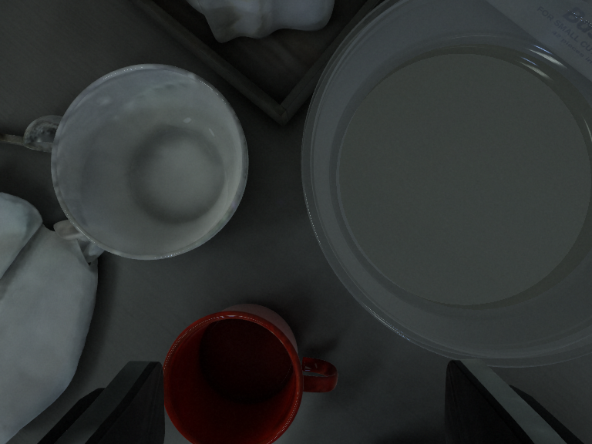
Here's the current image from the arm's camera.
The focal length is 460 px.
In three-dimensional space, how far apart are the red mug at <240, 361> and point <219, 435>? Reply in plain English.
~7.3cm
Distance of the red mug at <240, 361> from the lens? Reply in plain English.
The depth is 36.8cm.
Can you tell how far point <158, 279> is from the camera? Reply in plain English.
It's about 37.4cm away.
Check: point <219, 435> nearer than 19cm to camera? (Y/N)
N
Please give distance of point <56, 358> from point <564, 418>. Reply in plain English.
Looks like 40.1cm.
